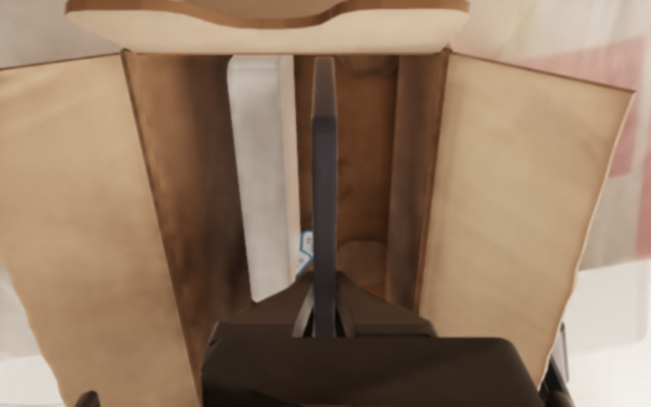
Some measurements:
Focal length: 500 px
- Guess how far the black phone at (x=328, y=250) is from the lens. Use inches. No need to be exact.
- Looks like 7 in.
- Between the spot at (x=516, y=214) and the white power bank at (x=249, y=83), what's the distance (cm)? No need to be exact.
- approx 13 cm
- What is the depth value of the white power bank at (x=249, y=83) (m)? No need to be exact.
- Estimated at 0.22 m.
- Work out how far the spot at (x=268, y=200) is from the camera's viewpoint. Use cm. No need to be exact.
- 26 cm or so.
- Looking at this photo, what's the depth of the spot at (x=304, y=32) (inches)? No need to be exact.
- Its depth is about 5 in.
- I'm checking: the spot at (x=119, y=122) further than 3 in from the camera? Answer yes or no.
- yes
